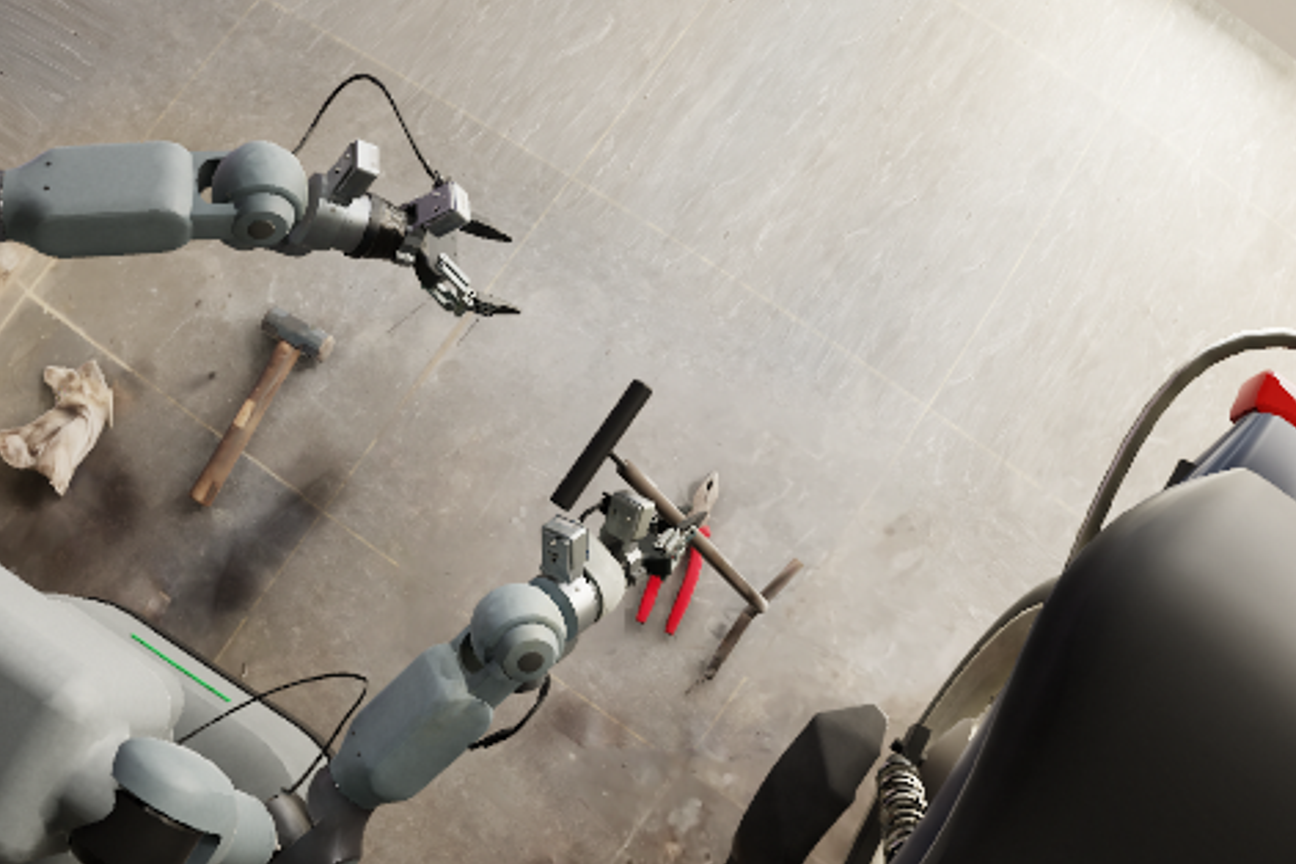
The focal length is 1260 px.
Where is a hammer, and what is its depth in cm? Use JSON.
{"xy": [298, 339], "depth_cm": 178.9}
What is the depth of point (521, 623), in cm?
121.8
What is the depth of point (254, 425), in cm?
179.9
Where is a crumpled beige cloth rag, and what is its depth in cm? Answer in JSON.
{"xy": [72, 386], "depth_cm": 184.4}
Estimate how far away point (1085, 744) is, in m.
0.81
